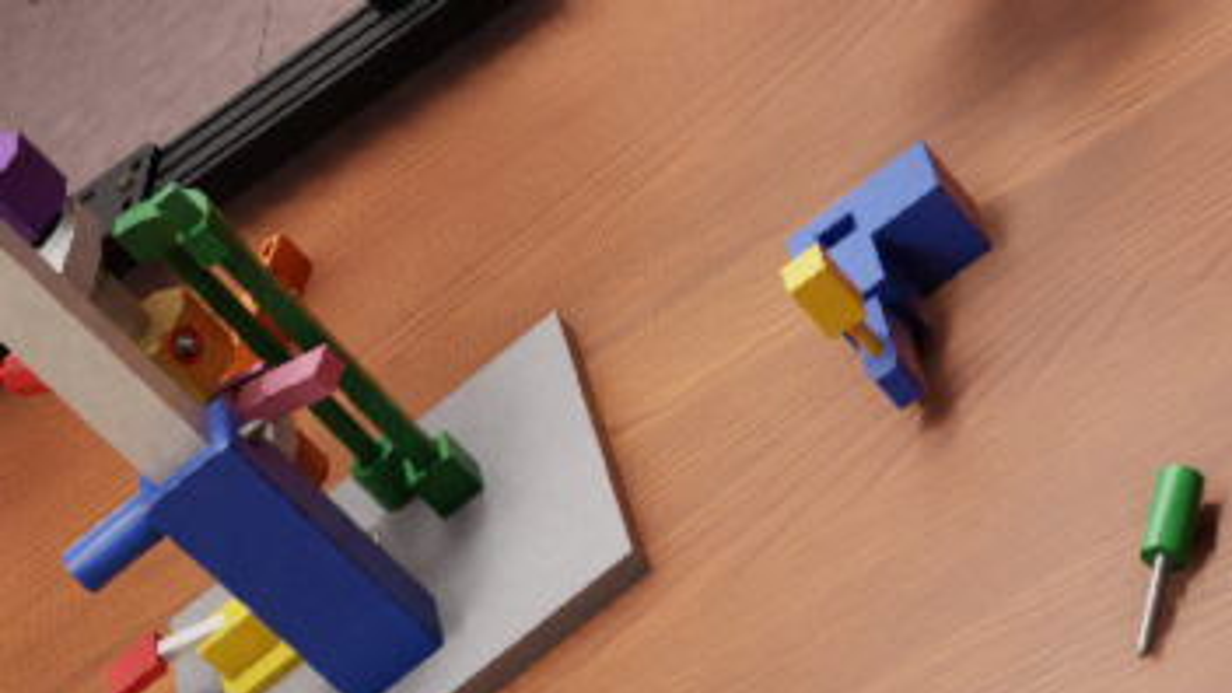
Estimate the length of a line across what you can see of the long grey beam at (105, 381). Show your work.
True span ≈ 9.2 cm
Opposite edges: (27, 242), (162, 482)
Apparent span = √((162 - 27)² + (482 - 242)²) = 275 px
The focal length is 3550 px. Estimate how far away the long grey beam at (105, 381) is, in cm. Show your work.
Depth = focal length · true span / apparent span = 3550 · 9.2 / 275 = 118.8 cm
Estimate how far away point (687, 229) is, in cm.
137.9
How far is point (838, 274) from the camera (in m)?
1.147
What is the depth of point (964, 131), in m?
1.292
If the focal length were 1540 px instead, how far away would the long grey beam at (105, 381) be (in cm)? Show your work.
Depth = focal length · true span / apparent span = 1540 · 9.2 / 275 = 51.5 cm
